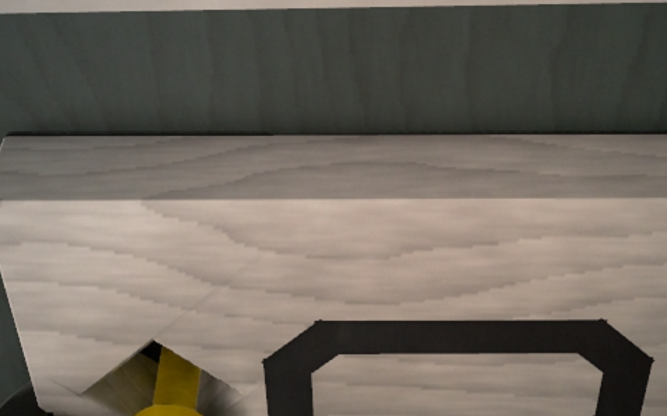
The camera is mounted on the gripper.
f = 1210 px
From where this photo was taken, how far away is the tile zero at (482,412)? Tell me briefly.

The camera is 12.5 cm from the tile zero at (482,412).

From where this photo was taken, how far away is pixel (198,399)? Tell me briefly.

The camera is 12.9 cm from pixel (198,399).

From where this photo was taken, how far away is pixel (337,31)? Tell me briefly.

The camera is 10.8 cm from pixel (337,31).

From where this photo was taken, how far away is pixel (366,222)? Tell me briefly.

The camera is 10.8 cm from pixel (366,222).

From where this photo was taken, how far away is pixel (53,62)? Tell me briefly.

The camera is 11.0 cm from pixel (53,62).

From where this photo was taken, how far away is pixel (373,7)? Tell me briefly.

The camera is 10.6 cm from pixel (373,7).

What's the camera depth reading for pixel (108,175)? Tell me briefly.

Depth: 11.0 cm.

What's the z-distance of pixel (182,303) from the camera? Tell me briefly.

It's 11.5 cm away.

